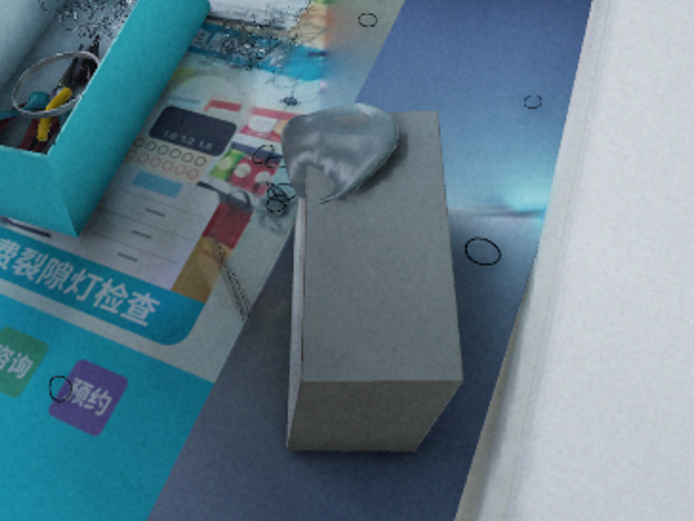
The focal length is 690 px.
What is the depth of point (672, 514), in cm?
23.9
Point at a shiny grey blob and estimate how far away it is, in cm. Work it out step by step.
Position in the image: (315, 136)
Endpoints: (284, 165), (398, 137)
Span in the image = sqrt((398 - 284)^2 + (165 - 137)^2) = 117 px
Physical span: about 7.4 cm
Distance = focal length * physical span / span in the image = 690 * 7.4 / 117 = 43.6 cm
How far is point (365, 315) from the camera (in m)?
0.381
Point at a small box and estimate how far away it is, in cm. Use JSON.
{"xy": [365, 363], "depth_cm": 36.7}
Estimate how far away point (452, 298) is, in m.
0.381
